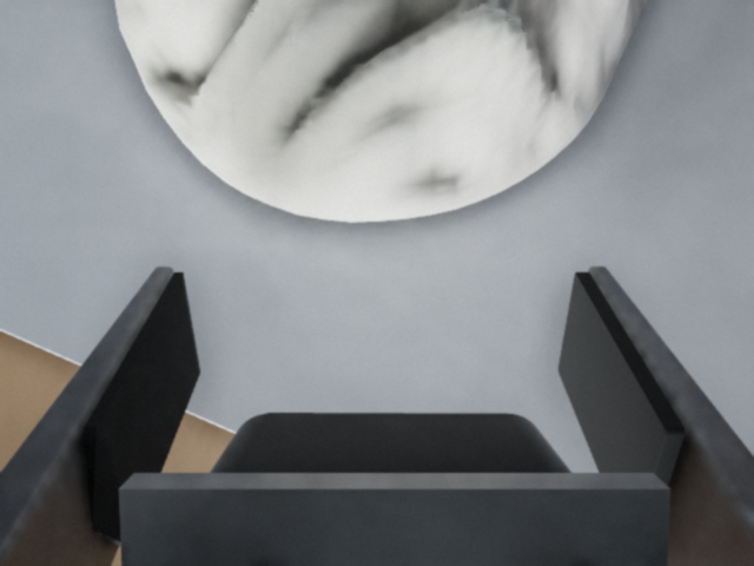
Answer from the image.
so is the spot at (53,20) left of the tool tip or what
True or false?
true
the 3d offset from hand to the spot at (71,103) in hand frame
88 millimetres to the left, 37 millimetres up and 57 millimetres forward
By how much should the gripper move forward to bring its tips level with the spot at (75,52)?
64 millimetres
How far apart sideways are the gripper tips and the spot at (75,52), and in what direction?
87 millimetres to the left
